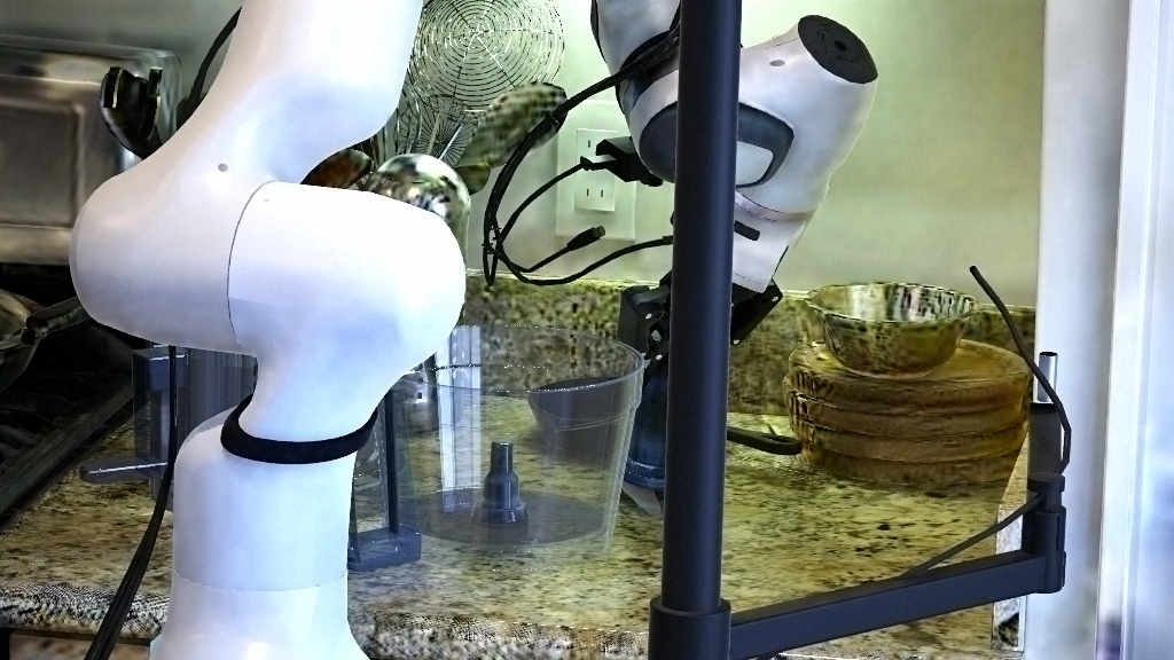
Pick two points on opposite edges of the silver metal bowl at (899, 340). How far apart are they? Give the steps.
Physical size ≈ 11.3 cm
Edge pixels: (818, 325), (962, 334)
Apparent size = √((962 - 818)² + (334 - 325)²) = 144 px
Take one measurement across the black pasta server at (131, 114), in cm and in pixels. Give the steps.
Physical size ≈ 6.1 cm
Edge pixels: (131, 74), (131, 152)
Apparent size = 152 - 74 = 78 px
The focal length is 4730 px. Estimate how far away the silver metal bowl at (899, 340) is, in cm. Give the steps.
Distance from the camera = focal length · physical size / apparent size = 4730 · 11.3 / 144 = 371.2 cm
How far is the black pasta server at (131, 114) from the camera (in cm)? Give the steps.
Distance from the camera = focal length · physical size / apparent size = 4730 · 6.1 / 78 = 369.9 cm
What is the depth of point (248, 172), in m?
2.931
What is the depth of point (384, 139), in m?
3.813
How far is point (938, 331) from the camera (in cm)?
369.2
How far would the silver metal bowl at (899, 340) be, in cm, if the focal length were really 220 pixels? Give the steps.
Distance from the camera = focal length · physical size / apparent size = 220 · 11.3 / 144 = 17.3 cm
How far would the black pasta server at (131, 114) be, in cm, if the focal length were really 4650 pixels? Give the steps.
Distance from the camera = focal length · physical size / apparent size = 4650 · 6.1 / 78 = 363.7 cm
